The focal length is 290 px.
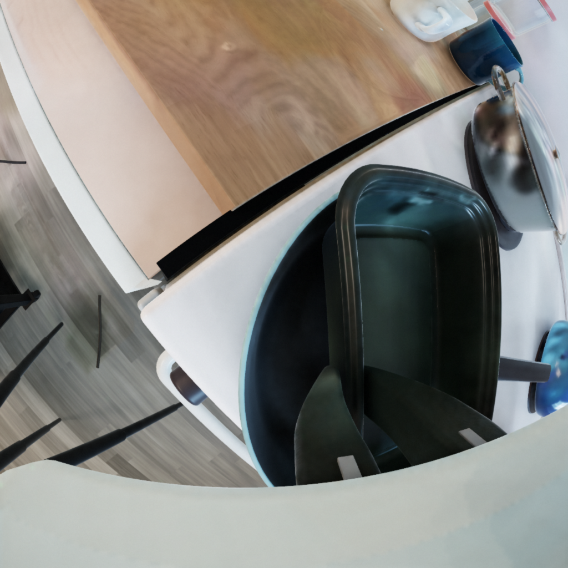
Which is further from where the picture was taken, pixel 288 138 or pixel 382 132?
pixel 382 132

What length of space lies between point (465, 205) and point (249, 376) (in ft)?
0.574

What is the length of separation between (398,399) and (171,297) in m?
0.138

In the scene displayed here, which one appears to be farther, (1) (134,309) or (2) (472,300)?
(1) (134,309)

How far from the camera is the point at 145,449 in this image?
37.54 inches

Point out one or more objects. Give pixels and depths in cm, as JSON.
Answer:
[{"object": "dark blue mug", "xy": [479, 51], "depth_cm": 25.4}, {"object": "pot lid", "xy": [546, 176], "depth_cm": 21.6}, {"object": "steel pot", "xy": [521, 183], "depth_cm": 23.5}]

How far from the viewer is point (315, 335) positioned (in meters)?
0.187

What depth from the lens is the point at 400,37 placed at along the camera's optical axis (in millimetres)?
250

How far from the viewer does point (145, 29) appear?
143mm

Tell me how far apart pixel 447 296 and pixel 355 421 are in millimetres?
137

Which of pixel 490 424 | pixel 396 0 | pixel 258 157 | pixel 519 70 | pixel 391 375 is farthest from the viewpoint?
pixel 519 70

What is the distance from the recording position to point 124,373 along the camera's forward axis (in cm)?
93.8

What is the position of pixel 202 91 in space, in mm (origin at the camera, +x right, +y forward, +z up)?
(-56, 164, 132)

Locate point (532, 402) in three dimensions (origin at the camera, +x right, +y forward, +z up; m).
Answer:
(0.535, 0.426, -0.256)

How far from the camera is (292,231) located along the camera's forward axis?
200 mm

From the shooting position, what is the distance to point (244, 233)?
190mm

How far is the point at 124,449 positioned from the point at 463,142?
1.374 meters

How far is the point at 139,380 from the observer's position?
96.0cm
